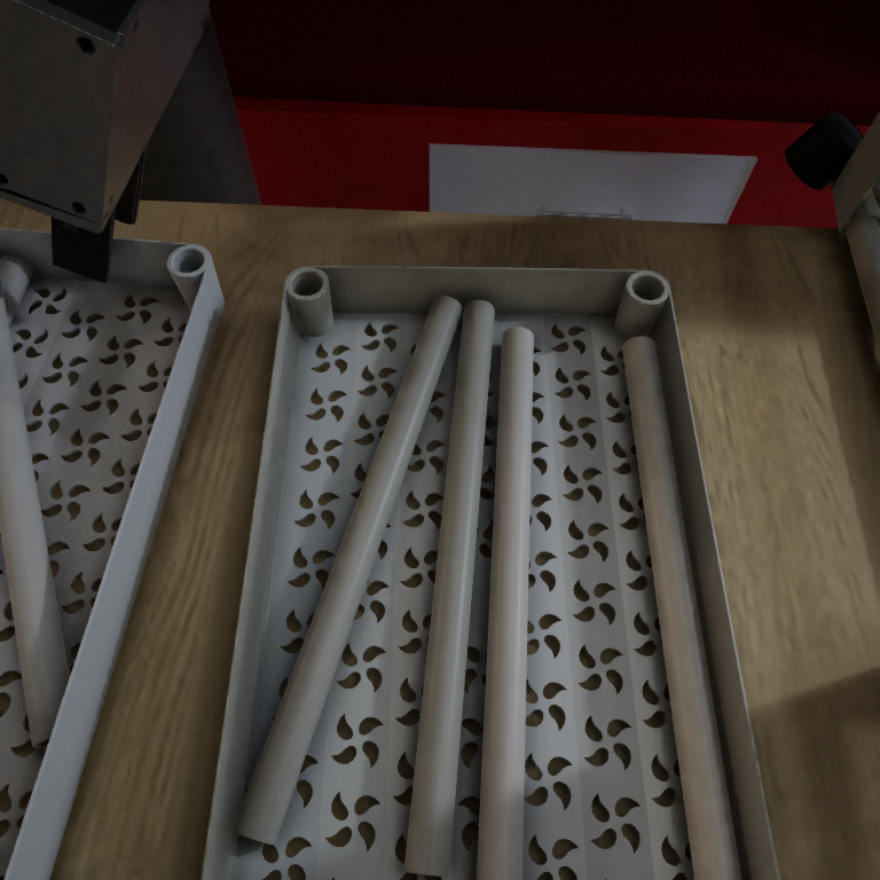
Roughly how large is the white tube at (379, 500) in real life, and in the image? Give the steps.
Physical span ≈ 26.0 cm
Endpoints: (252, 839), (455, 299)
Apparent span = √((455 - 252)² + (839 - 299)²) = 577 px
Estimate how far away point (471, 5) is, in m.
1.261
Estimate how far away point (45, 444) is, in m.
0.357
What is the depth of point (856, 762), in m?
0.297
